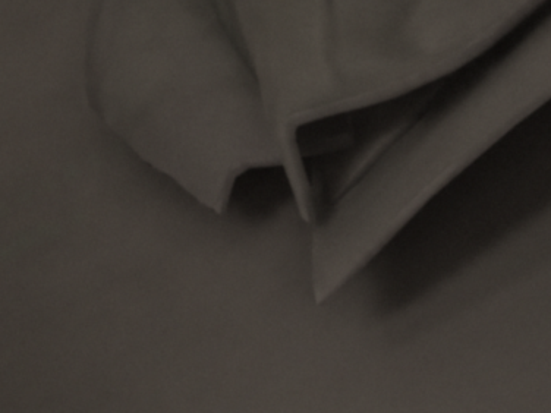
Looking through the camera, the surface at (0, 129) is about 56.2 centimeters away.
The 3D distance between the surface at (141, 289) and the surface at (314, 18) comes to 6.5 centimeters.
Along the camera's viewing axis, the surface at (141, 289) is 49.1 centimeters out.
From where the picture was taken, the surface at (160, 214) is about 50.6 centimeters away.
